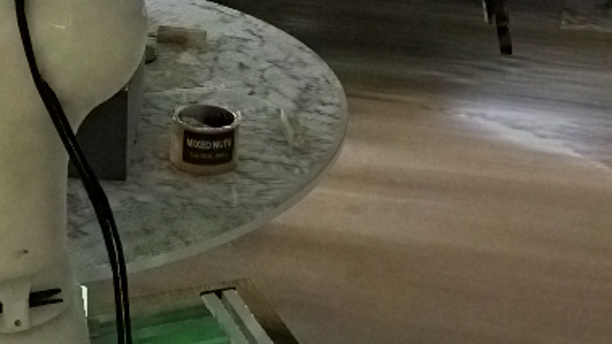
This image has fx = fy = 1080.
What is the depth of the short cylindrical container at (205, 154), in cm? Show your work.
Actual size: about 8.1 cm
Edge pixels: (171, 136), (238, 139)
Size in the image = sqrt((238 - 171)^2 + (139 - 136)^2) = 67 px
Depth = focal length * actual size / size in the image = 1080 * 8.1 / 67 = 130.6 cm
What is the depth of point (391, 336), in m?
2.29
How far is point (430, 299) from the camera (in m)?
2.43
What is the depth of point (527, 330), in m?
2.34
